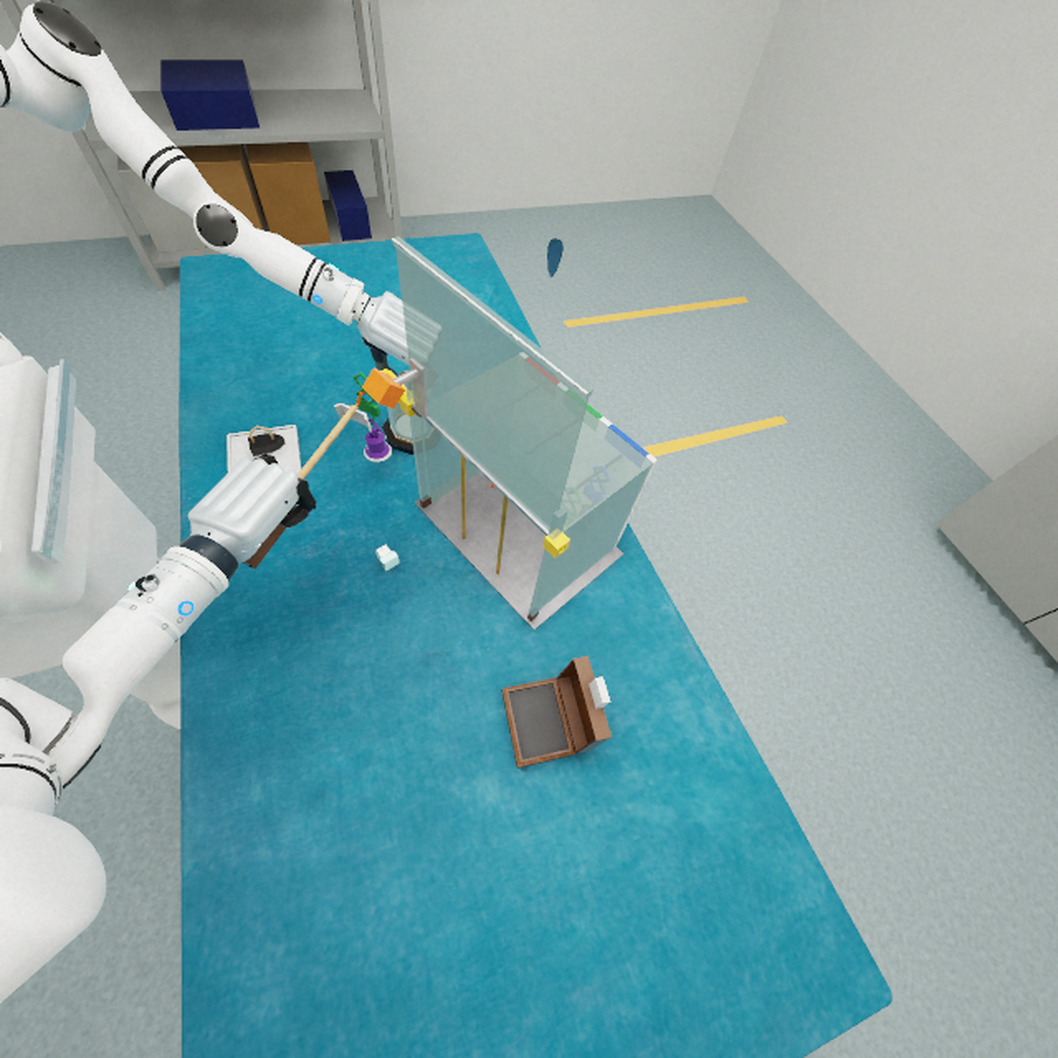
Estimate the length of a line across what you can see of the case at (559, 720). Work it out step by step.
Real span ≈ 9.7 cm
Opposite edges: (549, 679), (568, 755)
Apparent span = sqrt((568 - 549)^2 + (755 - 679)^2) = 78 px
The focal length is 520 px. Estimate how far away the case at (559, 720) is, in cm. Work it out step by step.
Distance from the camera = focal length * real span / apparent span = 520 * 9.7 / 78 = 64.7 cm
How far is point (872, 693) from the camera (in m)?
1.525
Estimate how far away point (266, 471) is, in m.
0.544
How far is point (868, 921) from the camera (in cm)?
121.9
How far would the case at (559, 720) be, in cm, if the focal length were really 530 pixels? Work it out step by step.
Distance from the camera = focal length * real span / apparent span = 530 * 9.7 / 78 = 65.9 cm
